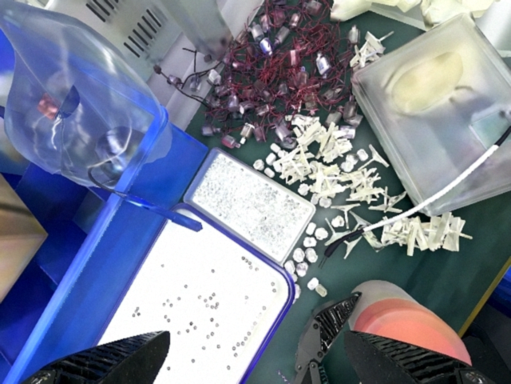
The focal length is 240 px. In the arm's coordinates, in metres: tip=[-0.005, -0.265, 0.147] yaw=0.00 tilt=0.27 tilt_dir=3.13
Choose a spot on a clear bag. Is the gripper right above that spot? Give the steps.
Clear bag: pixel (82, 127)
Going straight down, the gripper lands at: (287, 273)
Gap right in the image ≈ -0.178 m
Gap up in the image ≈ 0.151 m
Image right, in the arm's axes = (cos(yaw), sin(yaw)) = (cos(0.00), sin(0.00)) = (1.000, 0.000)
Image up, in the arm's axes = (-sin(yaw), cos(yaw)) = (0.000, 1.000)
Move = gap right × image right + gap up × image up = -0.178 × (1.000, 0.000) + 0.151 × (0.000, 1.000) = (-0.178, 0.151) m
New position = tip + move = (-0.005, -0.265) + (-0.178, 0.151) = (-0.183, -0.114) m
Length of the move = √((-0.178)² + 0.151²) = 0.233 m
Lined up (within 0.02 m)? 0.233 ≥ 0.02, so no
